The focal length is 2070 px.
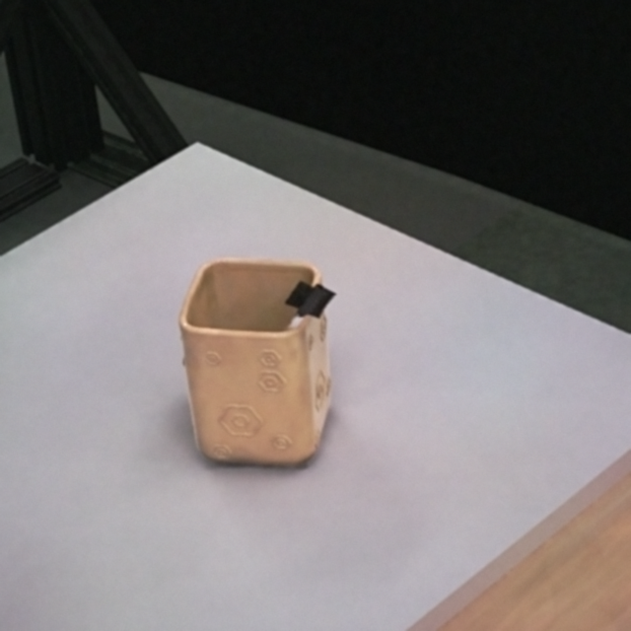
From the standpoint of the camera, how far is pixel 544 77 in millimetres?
2658

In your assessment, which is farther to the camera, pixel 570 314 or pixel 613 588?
pixel 570 314

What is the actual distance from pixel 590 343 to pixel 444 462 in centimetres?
15.8

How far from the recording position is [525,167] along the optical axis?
2758 millimetres

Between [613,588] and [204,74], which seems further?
[204,74]

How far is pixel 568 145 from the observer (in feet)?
8.819

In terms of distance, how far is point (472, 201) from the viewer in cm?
282.2

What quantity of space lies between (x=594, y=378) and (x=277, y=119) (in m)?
1.717

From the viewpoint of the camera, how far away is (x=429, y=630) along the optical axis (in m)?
1.217

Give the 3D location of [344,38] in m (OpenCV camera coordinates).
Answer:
(0.040, -0.384, 2.865)

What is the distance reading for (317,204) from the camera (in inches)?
62.09

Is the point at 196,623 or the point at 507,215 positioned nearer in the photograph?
the point at 196,623

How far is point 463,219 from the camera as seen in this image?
109.77 inches

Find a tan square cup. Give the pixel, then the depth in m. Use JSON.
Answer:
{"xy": [260, 370], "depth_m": 1.274}

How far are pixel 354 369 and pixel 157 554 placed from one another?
0.215 meters

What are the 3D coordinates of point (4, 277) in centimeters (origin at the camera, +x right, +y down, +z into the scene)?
(-23.0, -2.8, 152.9)

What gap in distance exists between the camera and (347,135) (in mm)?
2955

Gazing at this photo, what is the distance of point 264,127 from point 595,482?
1.789 meters
